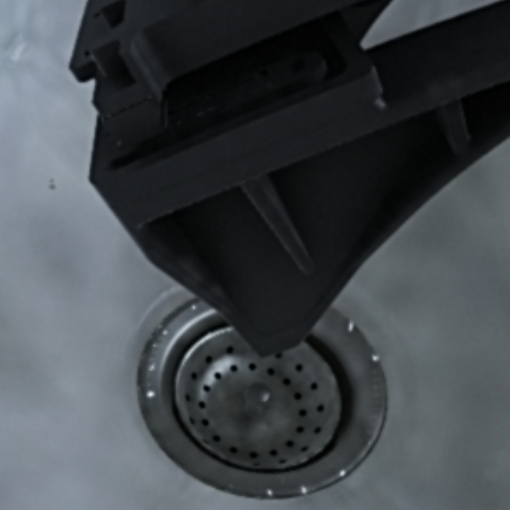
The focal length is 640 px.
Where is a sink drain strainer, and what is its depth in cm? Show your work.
Location: (217, 381)
Opposite edges: (174, 385), (339, 417)
Apparent span = √((339 - 174)² + (417 - 385)²) = 168 px
True span ≈ 7.9 cm
Distance from the camera = focal length · true span / apparent span = 640 · 7.9 / 168 = 30.1 cm
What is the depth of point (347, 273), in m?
0.146
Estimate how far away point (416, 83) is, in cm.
9.6
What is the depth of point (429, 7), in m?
0.409
